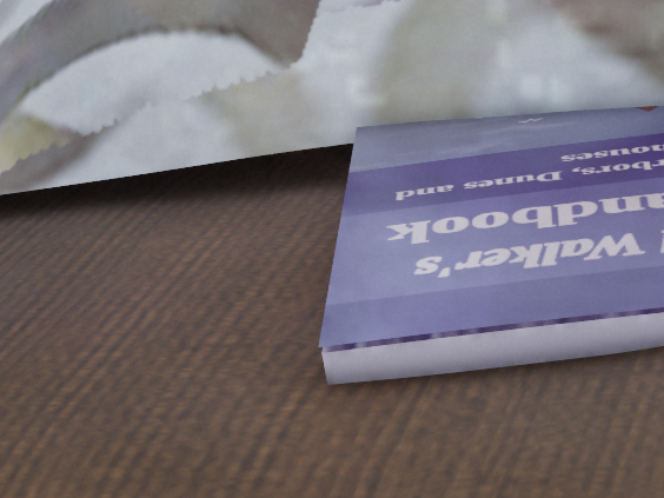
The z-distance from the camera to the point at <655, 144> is 0.411 metres.
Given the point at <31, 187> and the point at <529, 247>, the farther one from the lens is the point at <31, 187>.
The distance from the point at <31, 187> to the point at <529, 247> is 0.143 metres.
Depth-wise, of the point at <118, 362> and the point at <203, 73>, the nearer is the point at <118, 362>.
